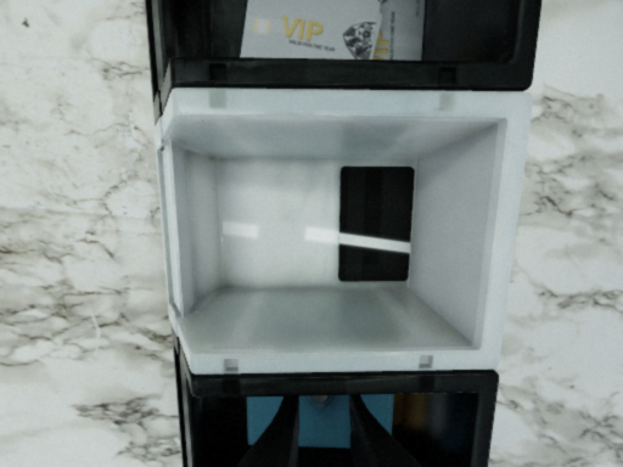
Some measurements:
depth of the surface at (458, 166)
Answer in centimetres. Round it. Answer: 12 cm
depth of the surface at (44, 17)
Answer in centimetres. Round it. Answer: 15 cm
depth of the black slab seen at (364, 211)
Answer in centimetres. Round it. Answer: 17 cm
depth of the black bin seen at (500, 43)
Answer in centimetres. Round it. Answer: 9 cm
